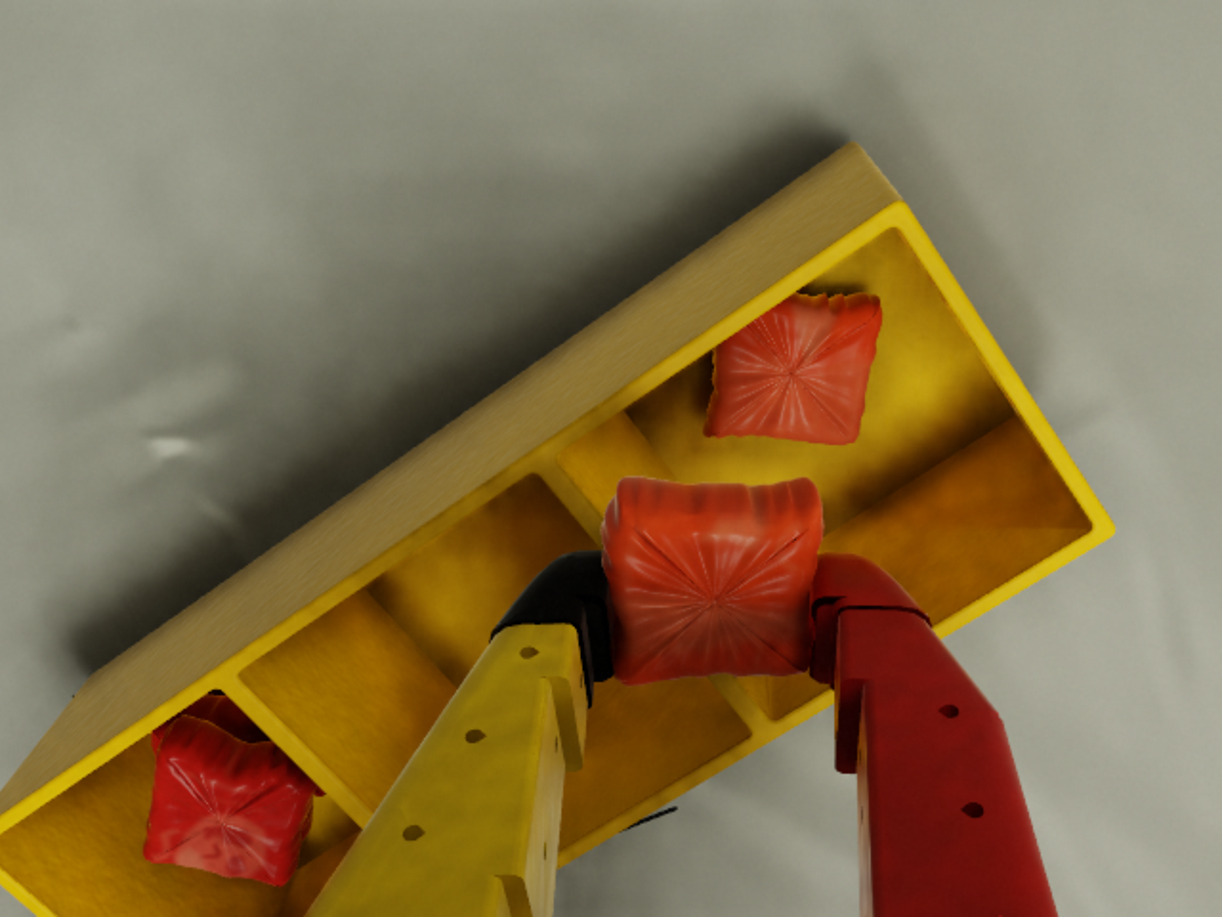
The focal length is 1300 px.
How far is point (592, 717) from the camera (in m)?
0.194
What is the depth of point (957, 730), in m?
0.107
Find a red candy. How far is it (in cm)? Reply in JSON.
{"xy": [214, 812], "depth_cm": 17.5}
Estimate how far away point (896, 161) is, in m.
0.175
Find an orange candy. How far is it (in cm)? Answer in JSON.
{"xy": [715, 564], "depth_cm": 12.2}
